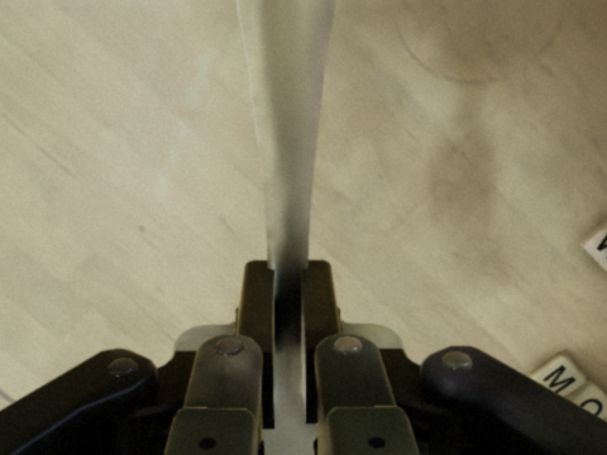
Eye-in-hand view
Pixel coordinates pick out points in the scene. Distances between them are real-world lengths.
Kindly provide the distance between pixel <228, 168> and pixel <368, 27>. -> 8.1 cm
How far is pixel <77, 259> from me, looking through this camera? -> 30.3 cm
Which is nearer to us in this shot, pixel <441, 389> or pixel <598, 135>? -> Pixel <441, 389>
Is pixel <578, 402> nearer the camera than pixel <368, 27>, or is it the reverse? -> Pixel <368, 27>
What is the direct line distance between pixel <77, 259> and pixel <441, 389>? -> 22.6 cm
How far away does pixel <460, 18> sit from the point where this was shot? -> 27.0 cm
